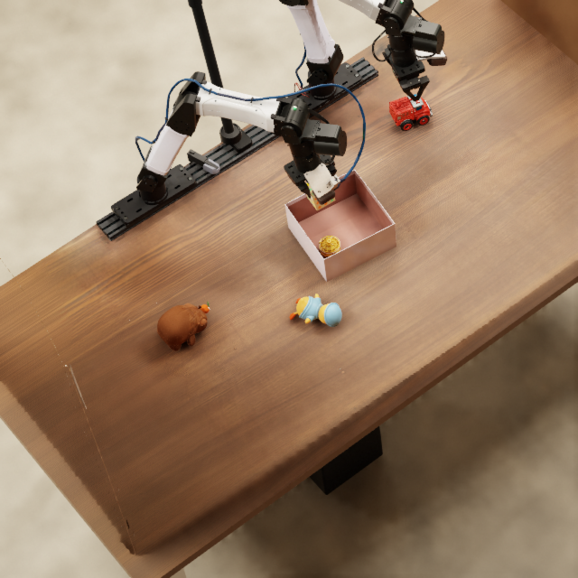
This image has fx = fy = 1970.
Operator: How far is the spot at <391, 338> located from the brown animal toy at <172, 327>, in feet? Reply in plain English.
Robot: approx 1.6 feet
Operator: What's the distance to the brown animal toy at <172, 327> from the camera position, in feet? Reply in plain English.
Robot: Roughly 14.5 feet from the viewpoint.
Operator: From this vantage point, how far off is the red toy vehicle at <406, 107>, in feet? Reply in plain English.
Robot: Looks like 15.5 feet.
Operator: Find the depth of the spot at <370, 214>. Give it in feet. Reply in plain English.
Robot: 15.2 feet, roughly.
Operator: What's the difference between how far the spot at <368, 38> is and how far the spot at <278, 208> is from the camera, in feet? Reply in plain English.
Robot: The spot at <368, 38> sits 4.1 feet further back.
